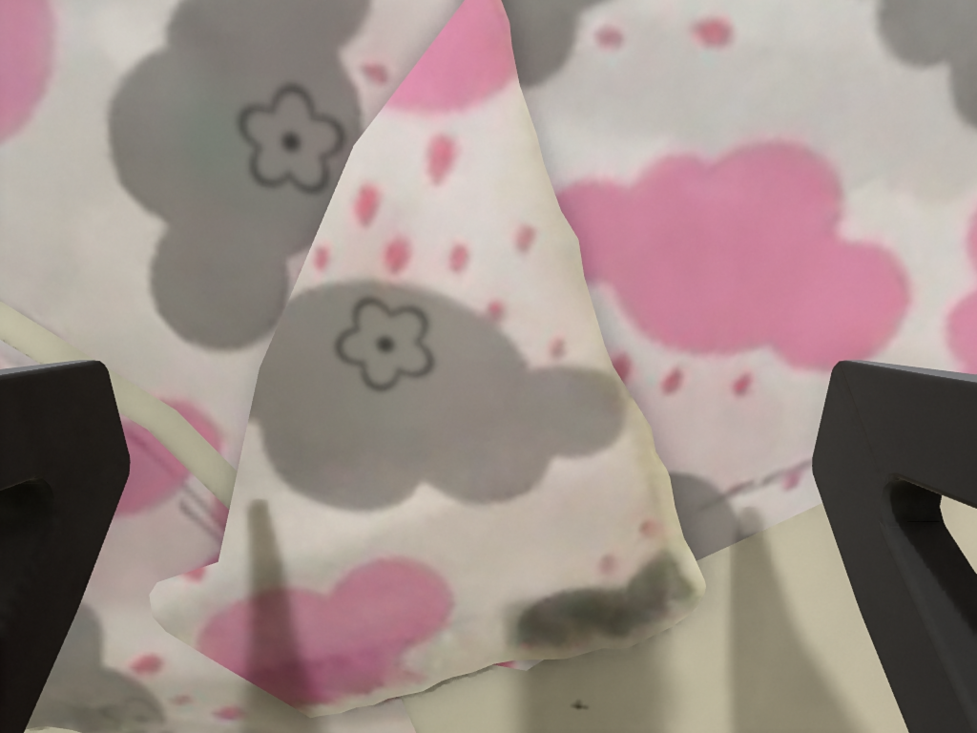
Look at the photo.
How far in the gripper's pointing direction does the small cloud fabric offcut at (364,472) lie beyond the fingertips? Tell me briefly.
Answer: 0.029 meters or so.
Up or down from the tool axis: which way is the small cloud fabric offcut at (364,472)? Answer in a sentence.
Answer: It's down in the gripper's frame.
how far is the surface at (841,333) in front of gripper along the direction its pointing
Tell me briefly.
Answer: 0.035 meters ahead.
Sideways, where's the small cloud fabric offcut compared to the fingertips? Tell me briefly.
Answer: Looks like 0.018 meters left.
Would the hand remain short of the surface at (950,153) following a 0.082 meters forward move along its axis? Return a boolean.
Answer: false
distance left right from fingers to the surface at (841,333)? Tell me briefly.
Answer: Estimate: 0.057 meters right.
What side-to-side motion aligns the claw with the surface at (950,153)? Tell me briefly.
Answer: About 0.068 meters right.
